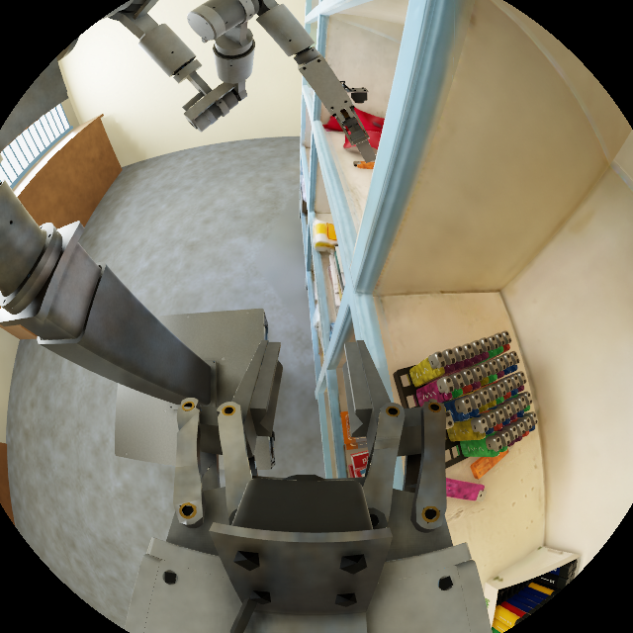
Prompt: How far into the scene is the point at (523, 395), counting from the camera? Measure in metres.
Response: 0.210 metres.

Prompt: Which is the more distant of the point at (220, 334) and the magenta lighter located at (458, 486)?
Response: The point at (220, 334).

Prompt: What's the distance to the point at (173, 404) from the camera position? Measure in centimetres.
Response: 73.1 centimetres.

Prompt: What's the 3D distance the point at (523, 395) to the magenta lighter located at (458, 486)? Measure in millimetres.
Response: 131 millimetres.

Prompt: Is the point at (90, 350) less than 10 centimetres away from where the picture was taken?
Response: No.

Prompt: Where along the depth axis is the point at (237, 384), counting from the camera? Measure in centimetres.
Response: 79.4 centimetres.

